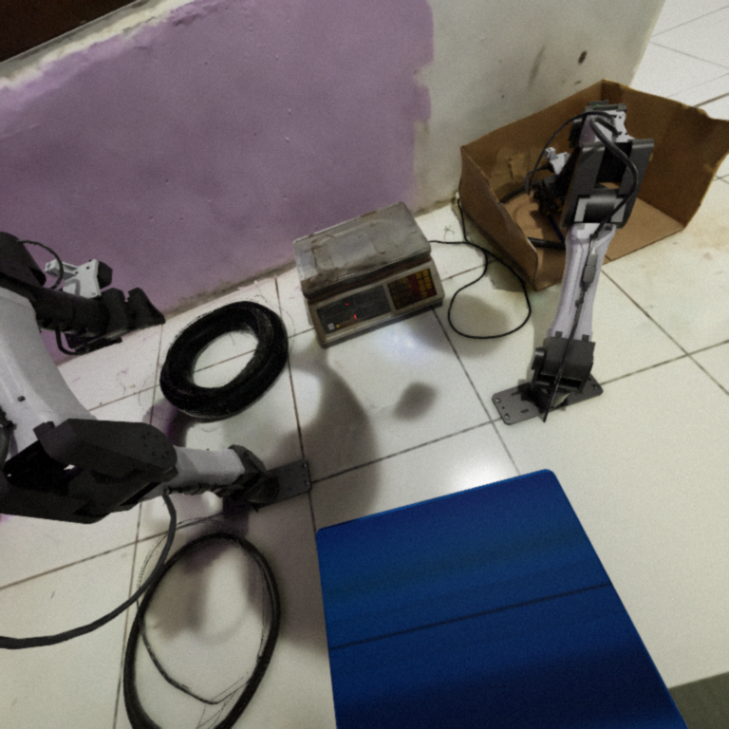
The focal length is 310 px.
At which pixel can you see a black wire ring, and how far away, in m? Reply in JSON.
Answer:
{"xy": [231, 717], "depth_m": 0.488}

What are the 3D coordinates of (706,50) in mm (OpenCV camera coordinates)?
(1207, -1107, 1094)

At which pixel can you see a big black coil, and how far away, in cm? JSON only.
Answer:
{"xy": [256, 382], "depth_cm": 76.2}

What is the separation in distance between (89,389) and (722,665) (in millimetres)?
1468

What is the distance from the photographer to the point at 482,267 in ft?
2.762

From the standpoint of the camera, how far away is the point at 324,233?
0.866 metres

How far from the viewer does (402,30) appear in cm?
64.2

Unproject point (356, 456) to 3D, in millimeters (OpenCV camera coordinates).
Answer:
(-17, 197, 668)

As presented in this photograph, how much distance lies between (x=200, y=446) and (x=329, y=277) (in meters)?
0.525

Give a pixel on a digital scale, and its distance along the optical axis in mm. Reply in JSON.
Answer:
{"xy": [384, 289], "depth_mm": 778}

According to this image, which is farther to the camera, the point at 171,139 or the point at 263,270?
the point at 263,270

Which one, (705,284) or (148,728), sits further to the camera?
(705,284)

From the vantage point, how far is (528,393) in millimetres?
636

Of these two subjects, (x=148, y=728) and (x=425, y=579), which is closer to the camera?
(x=425, y=579)

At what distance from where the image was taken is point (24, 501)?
0.266 m

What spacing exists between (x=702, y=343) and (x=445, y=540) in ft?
2.223

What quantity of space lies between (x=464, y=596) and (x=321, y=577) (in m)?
0.171

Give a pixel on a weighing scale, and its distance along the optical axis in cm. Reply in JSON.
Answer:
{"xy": [401, 234], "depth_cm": 79.1}

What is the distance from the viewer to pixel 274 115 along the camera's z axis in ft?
2.272

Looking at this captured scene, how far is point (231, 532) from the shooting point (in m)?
0.649

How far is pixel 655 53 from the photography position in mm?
1157
